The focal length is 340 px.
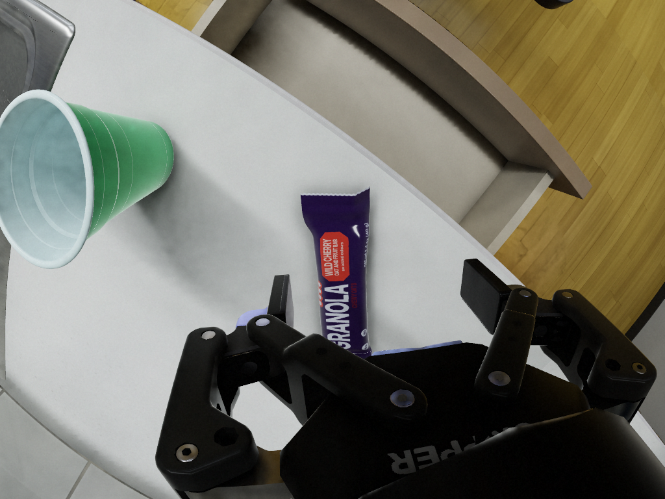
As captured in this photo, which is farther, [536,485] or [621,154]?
[621,154]

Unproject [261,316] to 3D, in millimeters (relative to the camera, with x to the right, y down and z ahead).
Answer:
(-25, 23, 114)

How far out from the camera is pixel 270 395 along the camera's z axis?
0.997 ft

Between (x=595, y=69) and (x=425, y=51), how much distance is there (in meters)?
1.23

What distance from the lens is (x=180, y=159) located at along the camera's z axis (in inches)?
9.08

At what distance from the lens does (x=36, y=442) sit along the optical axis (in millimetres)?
336

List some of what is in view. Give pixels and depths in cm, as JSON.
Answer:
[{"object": "green cup", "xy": [78, 167], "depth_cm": 18.8}, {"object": "snack bar", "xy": [346, 316], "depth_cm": 25.2}]

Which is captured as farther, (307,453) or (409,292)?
(409,292)

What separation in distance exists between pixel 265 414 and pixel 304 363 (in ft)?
0.90

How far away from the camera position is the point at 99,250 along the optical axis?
0.26 m

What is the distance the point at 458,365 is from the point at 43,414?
2.039ft

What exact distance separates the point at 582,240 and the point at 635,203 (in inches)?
14.19

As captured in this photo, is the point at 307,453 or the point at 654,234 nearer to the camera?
the point at 307,453

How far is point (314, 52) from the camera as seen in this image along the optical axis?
1.133 feet

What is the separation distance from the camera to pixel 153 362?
297mm

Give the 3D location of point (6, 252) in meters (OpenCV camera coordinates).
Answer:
(-0.374, 0.003, 0.258)

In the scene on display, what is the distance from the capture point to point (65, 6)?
0.18 metres

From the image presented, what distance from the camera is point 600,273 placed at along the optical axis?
1.17m
